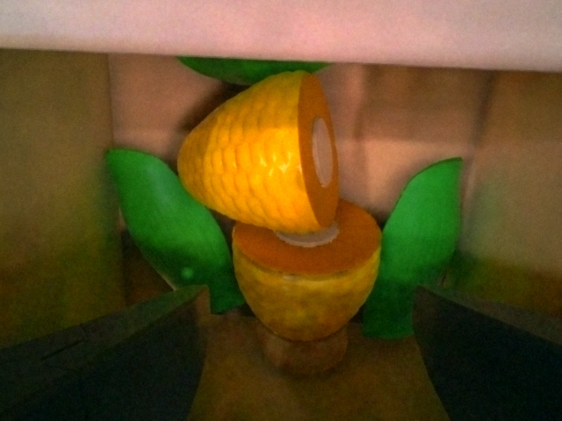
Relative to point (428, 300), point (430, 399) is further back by 3.0 centimetres.
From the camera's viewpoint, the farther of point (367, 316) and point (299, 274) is point (367, 316).
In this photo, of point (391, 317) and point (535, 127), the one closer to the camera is point (535, 127).
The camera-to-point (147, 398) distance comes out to 6.3 centimetres.
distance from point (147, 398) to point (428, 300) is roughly 5.5 centimetres
